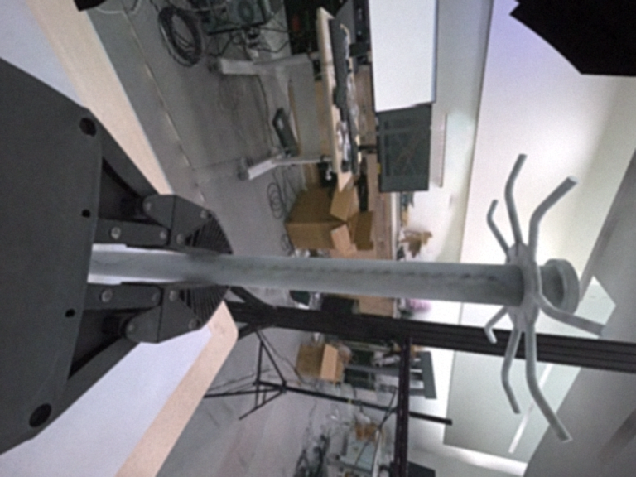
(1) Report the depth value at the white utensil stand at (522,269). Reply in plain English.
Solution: Depth: 11.9 centimetres.
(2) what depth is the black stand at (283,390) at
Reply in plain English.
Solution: 149.1 centimetres.
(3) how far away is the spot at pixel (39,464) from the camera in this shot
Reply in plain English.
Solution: Close to 29.9 centimetres.
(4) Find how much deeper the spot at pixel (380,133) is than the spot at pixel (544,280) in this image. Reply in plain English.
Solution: My estimate is 154.6 centimetres.
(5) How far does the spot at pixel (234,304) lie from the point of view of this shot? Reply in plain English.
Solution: Its depth is about 152.1 centimetres.
